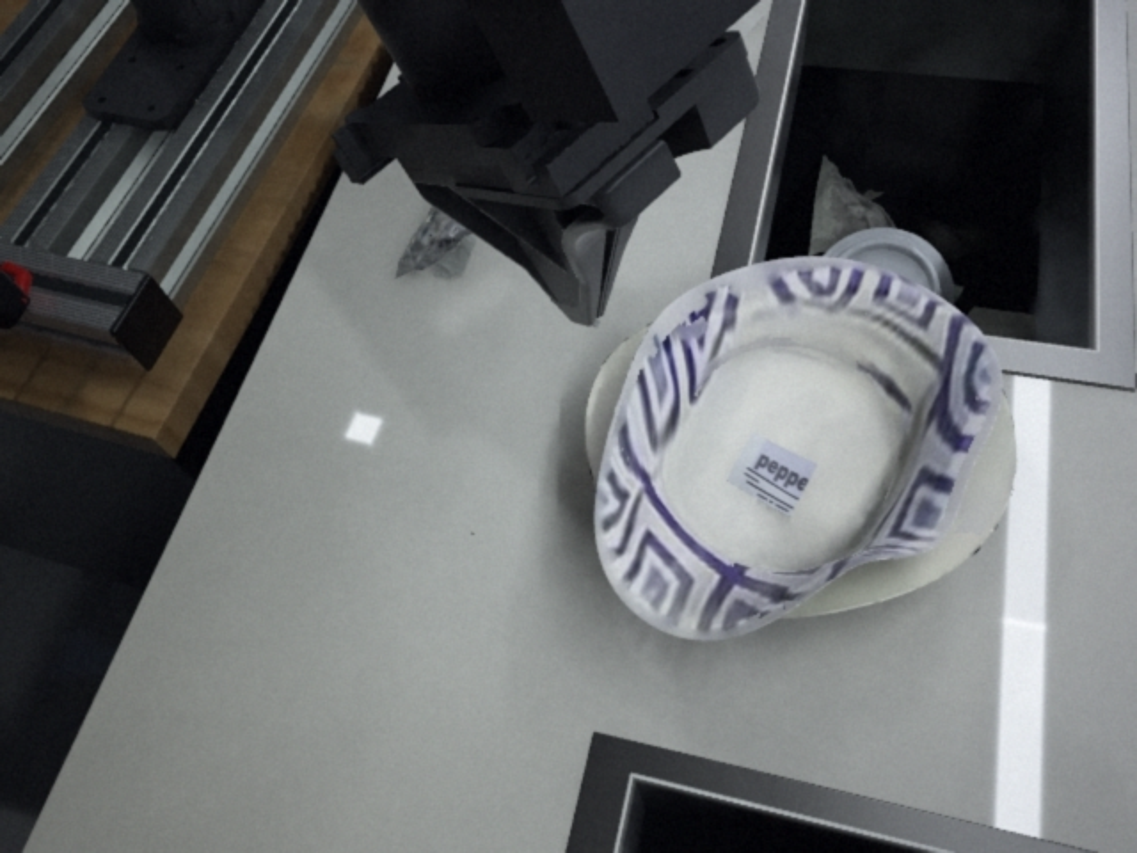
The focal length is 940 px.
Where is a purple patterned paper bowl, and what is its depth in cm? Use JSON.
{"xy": [777, 336], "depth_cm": 38.9}
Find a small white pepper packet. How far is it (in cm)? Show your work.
Pixel: (764, 468)
Endpoints: (739, 456), (803, 490)
Span in pixels = √((803 - 739)² + (490 - 456)²) = 72 px
Actual span ≈ 2.8 cm
Depth = focal length · actual span / span in pixels = 940 · 2.8 / 72 = 36.6 cm
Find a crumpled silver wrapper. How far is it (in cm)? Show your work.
Pixel: (452, 235)
Endpoints: (410, 240), (463, 269)
Span in pixels = √((463 - 410)² + (269 - 240)²) = 60 px
Actual span ≈ 3.1 cm
Depth = focal length · actual span / span in pixels = 940 · 3.1 / 60 = 48.6 cm
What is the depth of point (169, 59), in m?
0.658
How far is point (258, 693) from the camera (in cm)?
37.7
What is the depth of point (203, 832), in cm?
35.3
